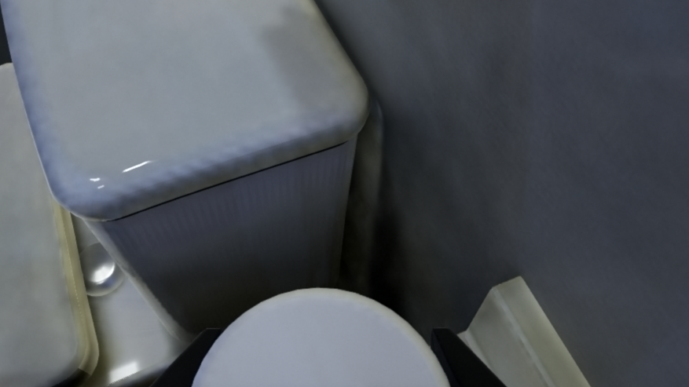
In the direction the gripper is pointing, how far off is the white toilet tank lid seen at (238, 83)?
a) 238 mm
b) 509 mm
c) 348 mm
d) 163 mm
=> a)
In the left-right direction, how far is the white toilet tank lid seen at (238, 83) from the fingers?
a) right 47 mm
b) left 47 mm
=> b)
